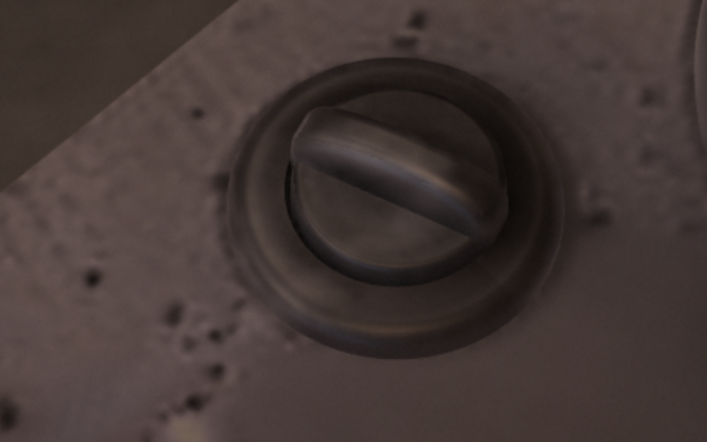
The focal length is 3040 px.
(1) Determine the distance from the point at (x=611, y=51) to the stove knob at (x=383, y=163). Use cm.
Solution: 5.4 cm
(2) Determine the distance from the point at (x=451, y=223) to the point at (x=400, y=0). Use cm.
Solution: 5.2 cm
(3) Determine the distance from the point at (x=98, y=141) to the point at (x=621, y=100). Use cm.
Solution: 8.7 cm
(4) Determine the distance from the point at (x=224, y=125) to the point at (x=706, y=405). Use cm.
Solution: 9.2 cm
